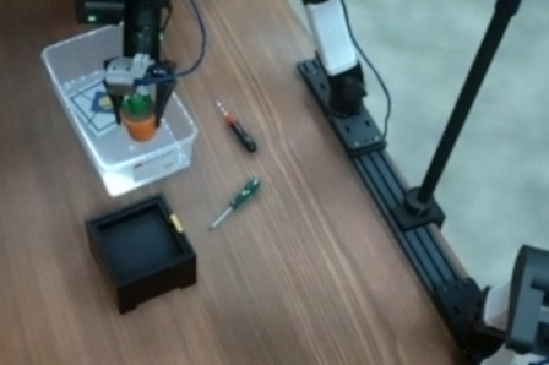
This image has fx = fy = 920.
(1) What is the width of the plinth?
Solution: 0.15 meters
(2) What's the camera depth reading for the cactus?
Solution: 1.38 meters
(3) Quick one: depth of the plinth?
Solution: 1.48 meters
(4) Estimate how far the plinth at 139,250 lies from the cactus at 139,126 in the physical scene.
Solution: 0.22 meters
